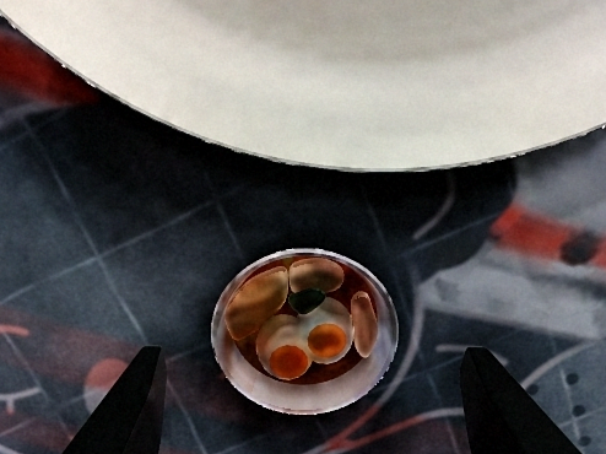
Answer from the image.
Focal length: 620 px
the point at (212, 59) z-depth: 13.2 cm
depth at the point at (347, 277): 14.5 cm
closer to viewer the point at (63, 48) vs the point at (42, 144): the point at (63, 48)
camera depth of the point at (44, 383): 16.7 cm
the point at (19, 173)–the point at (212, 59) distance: 5.6 cm
